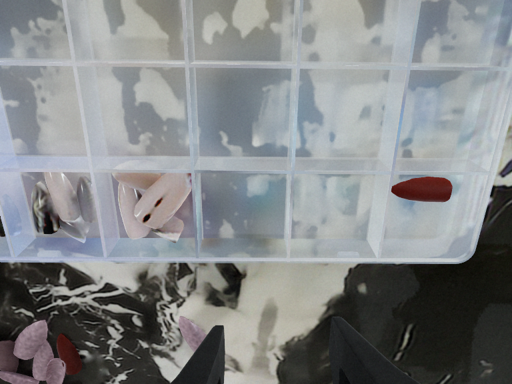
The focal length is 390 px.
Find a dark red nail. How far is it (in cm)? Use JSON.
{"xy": [438, 193], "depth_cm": 14.1}
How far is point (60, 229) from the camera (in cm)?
14.7
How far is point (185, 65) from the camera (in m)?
0.11
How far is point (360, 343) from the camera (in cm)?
9.9
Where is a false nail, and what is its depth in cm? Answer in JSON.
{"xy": [68, 200], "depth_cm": 14.1}
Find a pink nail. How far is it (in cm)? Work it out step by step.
Pixel: (33, 339)
Edge pixels: (22, 331), (41, 346)
Span in the image = sqrt((41 - 22)^2 + (346 - 331)^2) = 24 px
Actual span ≈ 1.0 cm
Distance from the camera = focal length * actual span / span in the image = 390 * 1.0 / 24 = 16.2 cm
